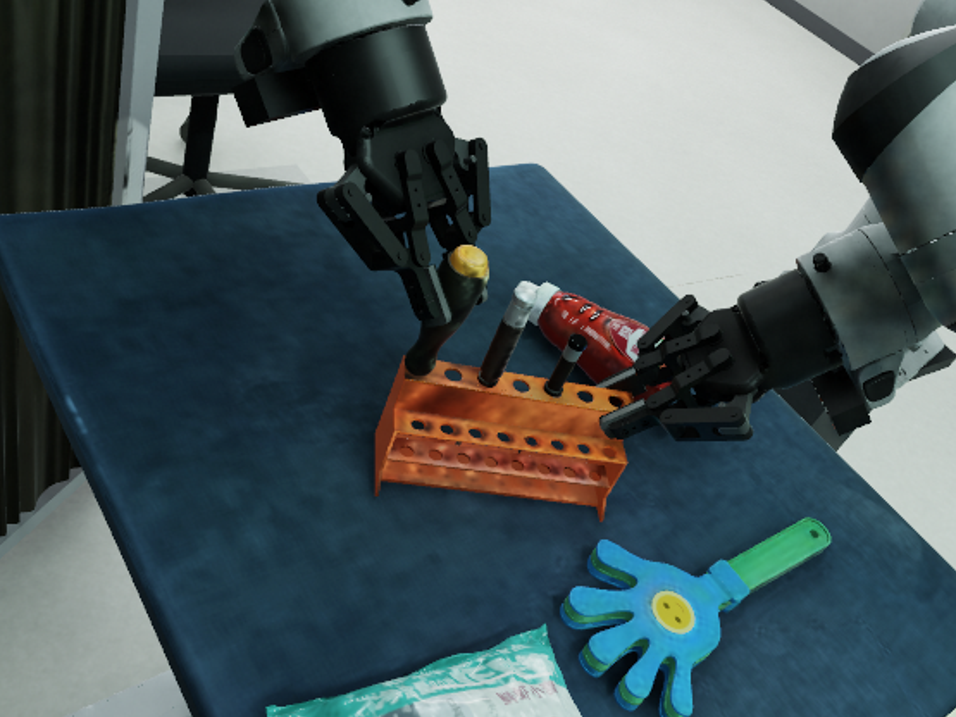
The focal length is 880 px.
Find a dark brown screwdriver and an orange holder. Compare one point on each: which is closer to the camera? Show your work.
Dark brown screwdriver: at (459, 283), depth ~ 53.7 cm
Orange holder: at (391, 462), depth ~ 64.5 cm
Compare the depths: 53.7 < 64.5
Answer: dark brown screwdriver
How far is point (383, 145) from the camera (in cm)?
51.6
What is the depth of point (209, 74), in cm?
144.6
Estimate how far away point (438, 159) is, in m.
0.538
